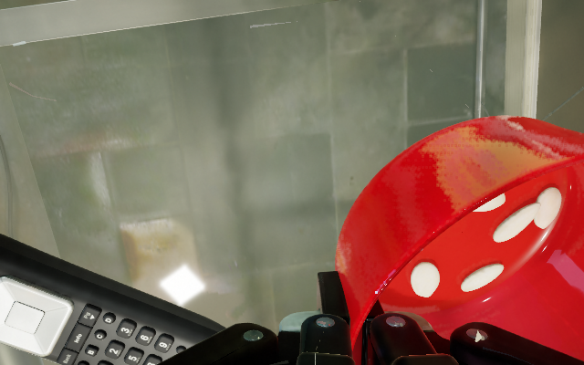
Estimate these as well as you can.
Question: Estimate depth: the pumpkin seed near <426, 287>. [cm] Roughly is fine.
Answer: 20

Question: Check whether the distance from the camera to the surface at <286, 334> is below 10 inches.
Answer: Yes.

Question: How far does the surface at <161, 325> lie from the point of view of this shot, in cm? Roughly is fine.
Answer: 24

